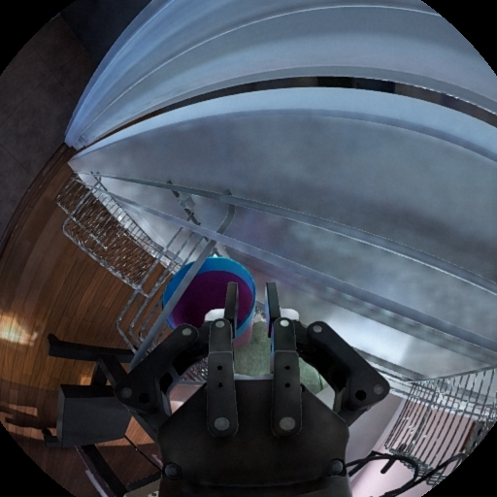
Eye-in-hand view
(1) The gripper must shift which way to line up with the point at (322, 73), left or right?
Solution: From what I can see, right.
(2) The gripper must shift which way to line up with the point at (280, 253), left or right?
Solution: From what I can see, right.
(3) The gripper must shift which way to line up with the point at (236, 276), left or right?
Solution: From what I can see, left.
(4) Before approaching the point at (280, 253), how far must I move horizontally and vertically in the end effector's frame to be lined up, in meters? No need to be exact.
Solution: Shift 0.02 m right and 0.03 m up.
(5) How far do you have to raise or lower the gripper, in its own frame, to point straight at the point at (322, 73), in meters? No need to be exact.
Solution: A correction of 0.16 m up.
